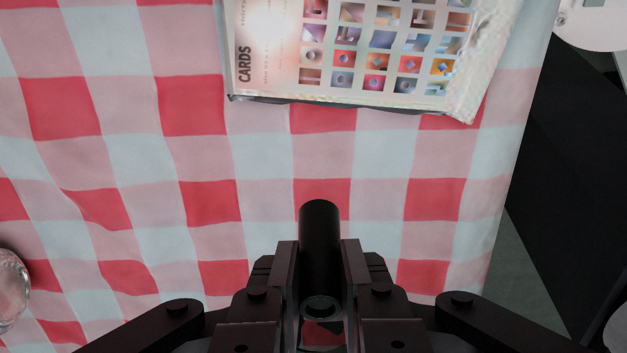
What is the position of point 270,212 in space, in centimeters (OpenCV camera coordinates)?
(-3.2, 2.7, 34.5)

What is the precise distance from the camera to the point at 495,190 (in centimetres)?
33.5

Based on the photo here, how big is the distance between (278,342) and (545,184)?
50.6cm

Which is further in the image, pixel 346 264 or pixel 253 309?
pixel 346 264

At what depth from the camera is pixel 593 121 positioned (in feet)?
1.79

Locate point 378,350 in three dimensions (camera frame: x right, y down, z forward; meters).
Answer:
(0.011, 0.031, 0.082)

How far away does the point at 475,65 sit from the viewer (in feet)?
0.87

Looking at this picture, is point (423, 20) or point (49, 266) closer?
point (423, 20)

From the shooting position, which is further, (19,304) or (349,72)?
(19,304)

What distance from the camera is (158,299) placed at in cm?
40.1

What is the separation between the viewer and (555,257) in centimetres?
50.4

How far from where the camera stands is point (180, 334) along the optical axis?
4.02 inches

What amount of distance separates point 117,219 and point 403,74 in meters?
0.23

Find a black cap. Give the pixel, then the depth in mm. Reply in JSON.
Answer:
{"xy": [319, 271], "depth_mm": 148}

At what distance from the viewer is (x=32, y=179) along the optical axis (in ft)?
1.06

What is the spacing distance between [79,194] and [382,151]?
21.1cm

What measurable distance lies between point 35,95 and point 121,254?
141mm

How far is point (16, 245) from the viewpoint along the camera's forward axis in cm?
36.2
